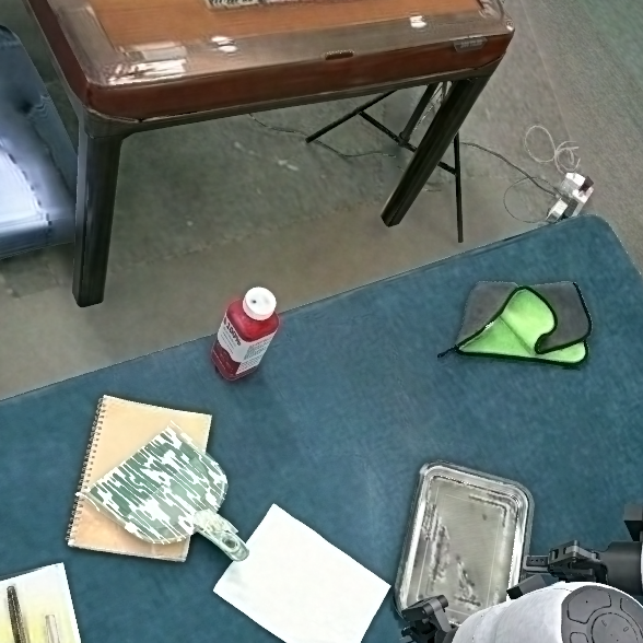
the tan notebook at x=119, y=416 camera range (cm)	110
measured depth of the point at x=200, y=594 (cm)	103
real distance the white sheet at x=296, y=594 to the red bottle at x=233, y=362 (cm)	33
